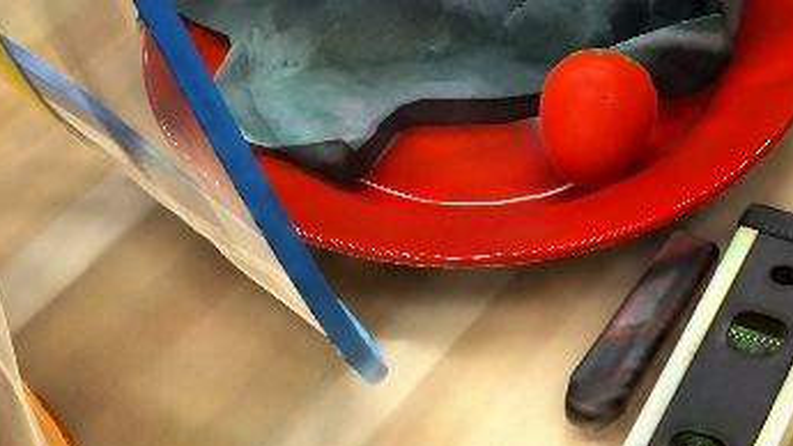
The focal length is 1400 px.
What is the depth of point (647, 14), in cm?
53.0
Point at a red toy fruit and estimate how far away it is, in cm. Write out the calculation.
Position in the image: (591, 97)
Edges: (598, 48), (598, 186)
Size in pixels = 186 − 48 = 138 px
Actual size ≈ 4.7 cm
Depth = focal length × actual size ÷ size in pixels = 1400 × 4.7 ÷ 138 = 47.7 cm
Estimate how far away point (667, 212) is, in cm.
45.5
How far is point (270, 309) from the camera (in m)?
0.483
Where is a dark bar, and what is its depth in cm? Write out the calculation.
Position in the image: (658, 306)
Edges: (613, 315), (666, 348)
Size in pixels = √((666 − 613)² + (348 − 315)²) = 62 px
Actual size ≈ 2.0 cm
Depth = focal length × actual size ÷ size in pixels = 1400 × 2.0 ÷ 62 = 45.2 cm
